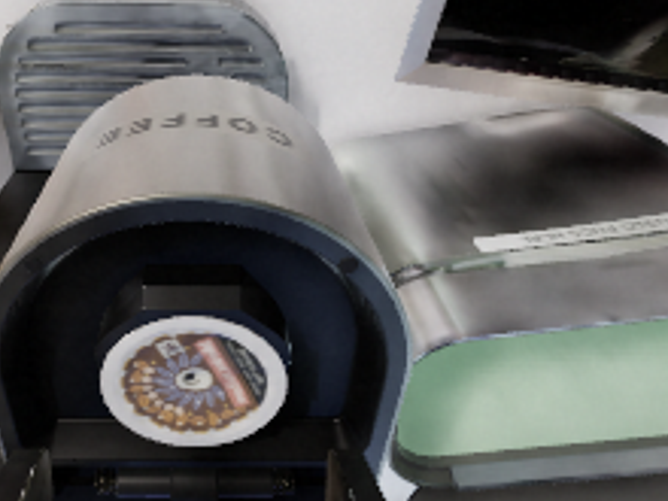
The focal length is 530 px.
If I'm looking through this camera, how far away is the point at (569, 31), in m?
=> 0.723 m.
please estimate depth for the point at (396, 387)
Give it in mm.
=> 159 mm.
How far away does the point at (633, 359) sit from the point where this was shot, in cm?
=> 39.2 cm.
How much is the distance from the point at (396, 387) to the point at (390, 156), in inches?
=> 10.5 in.
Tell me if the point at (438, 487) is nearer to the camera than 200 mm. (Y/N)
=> N.
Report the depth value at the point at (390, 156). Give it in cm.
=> 40.1 cm.
